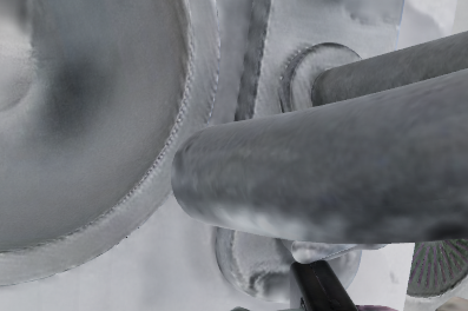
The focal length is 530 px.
As the gripper's camera sees it, which way, up or down, to aim at the surface at column 228, row 26? Tell me briefly.
Up, in the camera frame.

Right or left: which way to slide the gripper toward the surface at column 48, row 240? Tell me briefly.
Going by the photo, left.

For the surface at column 228, row 26, what's the left/right correction for the gripper in cm? Tell me briefly.
2.4 cm left to line up with the surface at column 228, row 26.

By how much should the gripper move forward to bring its tips level with the surface at column 48, row 240 in cm? Tell me briefly.
1.4 cm along the approach axis.

Depth of the surface at column 228, row 26 from the viewer in cm? Tell me briefly.
The camera is 19.7 cm from the surface at column 228, row 26.

Looking through the gripper camera, what's the vertical distance between the gripper's aim line and the surface at column 48, row 240 in cm? Tell me briefly.
That's 1.0 cm up, gripper frame.

